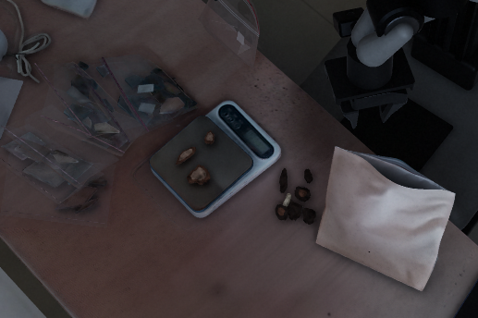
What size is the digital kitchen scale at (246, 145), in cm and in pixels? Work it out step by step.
Actual size ≈ 18.2 cm
Opposite edges: (172, 193), (256, 122)
Apparent size = sqrt((256 - 172)^2 + (193 - 122)^2) = 110 px
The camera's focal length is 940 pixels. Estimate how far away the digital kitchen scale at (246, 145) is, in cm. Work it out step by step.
Depth = focal length * actual size / apparent size = 940 * 18.2 / 110 = 155.5 cm
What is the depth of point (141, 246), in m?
1.44
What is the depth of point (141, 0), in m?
1.64
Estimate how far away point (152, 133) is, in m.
1.53
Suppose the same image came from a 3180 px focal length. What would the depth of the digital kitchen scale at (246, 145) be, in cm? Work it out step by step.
Depth = focal length * actual size / apparent size = 3180 * 18.2 / 110 = 526.1 cm
